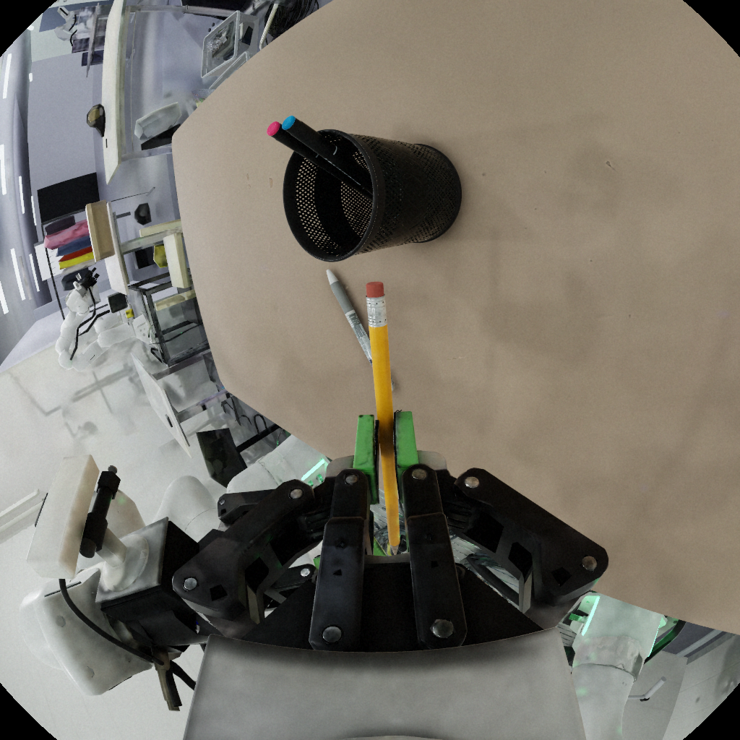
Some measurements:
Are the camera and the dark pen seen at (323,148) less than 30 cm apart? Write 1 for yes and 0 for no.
1

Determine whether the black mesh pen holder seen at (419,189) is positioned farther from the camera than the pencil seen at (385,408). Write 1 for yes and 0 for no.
1

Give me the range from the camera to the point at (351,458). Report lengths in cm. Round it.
13 cm from the camera.

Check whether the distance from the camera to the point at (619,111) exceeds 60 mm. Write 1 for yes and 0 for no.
1

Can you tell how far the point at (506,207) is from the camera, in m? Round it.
Roughly 0.20 m.

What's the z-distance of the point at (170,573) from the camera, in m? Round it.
Close to 0.14 m.

